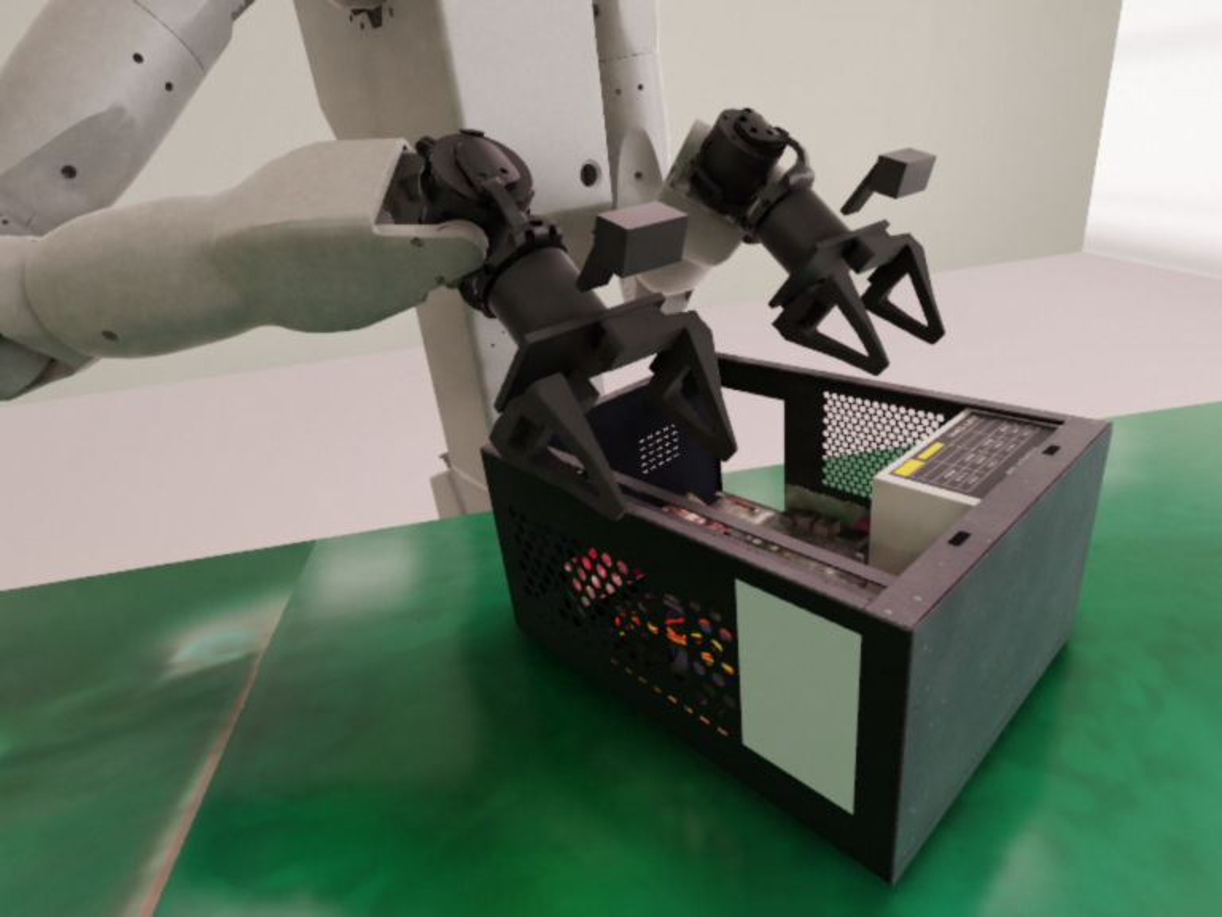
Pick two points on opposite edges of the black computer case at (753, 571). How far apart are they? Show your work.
Physical size ~ 32.3 cm
Edge pixels: (652, 719), (885, 382)
Size in pixels = sqrt((885 - 652)**2 + (719 - 382)**2) = 410 px
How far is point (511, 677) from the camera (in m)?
0.573
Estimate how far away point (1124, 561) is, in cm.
62.0
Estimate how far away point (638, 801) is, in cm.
45.6
